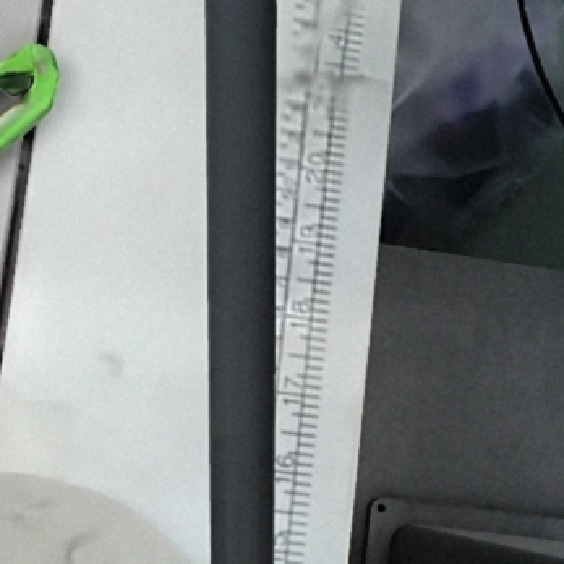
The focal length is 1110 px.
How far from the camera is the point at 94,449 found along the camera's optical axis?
352 mm

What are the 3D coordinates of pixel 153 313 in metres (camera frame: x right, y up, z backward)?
(-0.042, -0.010, -0.362)

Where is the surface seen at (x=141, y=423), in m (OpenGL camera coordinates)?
(-0.045, -0.046, -0.357)

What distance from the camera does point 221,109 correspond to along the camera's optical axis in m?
0.107

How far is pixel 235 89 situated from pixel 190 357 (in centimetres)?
26.1

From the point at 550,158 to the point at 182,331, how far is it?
96.0cm

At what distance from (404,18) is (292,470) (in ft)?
2.297

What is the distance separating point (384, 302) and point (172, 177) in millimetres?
529

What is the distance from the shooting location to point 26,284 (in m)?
0.355

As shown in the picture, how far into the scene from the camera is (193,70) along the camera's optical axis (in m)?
0.377

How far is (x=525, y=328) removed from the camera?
2.972 feet

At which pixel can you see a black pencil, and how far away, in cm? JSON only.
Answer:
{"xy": [247, 75], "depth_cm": 10.6}

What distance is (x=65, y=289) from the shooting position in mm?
357

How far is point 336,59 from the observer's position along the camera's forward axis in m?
0.388

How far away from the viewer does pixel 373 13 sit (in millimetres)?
393

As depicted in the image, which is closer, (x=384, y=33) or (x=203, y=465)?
(x=203, y=465)

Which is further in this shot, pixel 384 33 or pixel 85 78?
pixel 384 33
